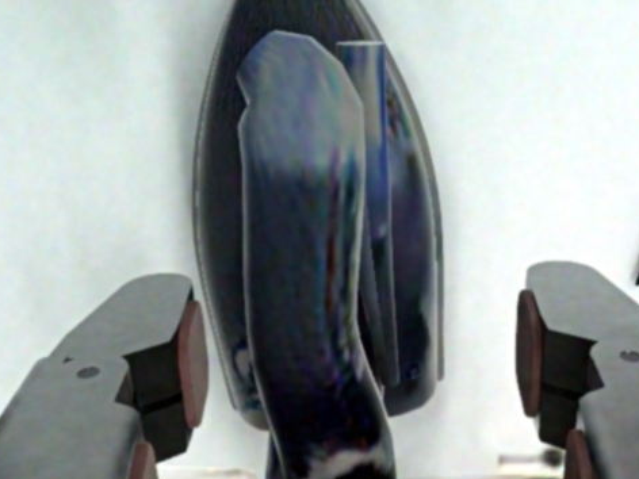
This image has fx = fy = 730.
Seen from the camera, the point at (90,471) lies at a depth of 5.2 inches.
The point at (571,268) has a depth from the camera of 8.3 inches.
In camera coordinates, the black iron @ (324,114) has a depth of 6.8 inches.
distance from the black iron @ (324,114) to the point at (90,471) is roughly 3.6 inches
Seen from the camera, of the point at (383,437) and the point at (25,199) the further one is the point at (25,199).
In camera coordinates, the point at (343,268) has a depth of 7.3 inches.
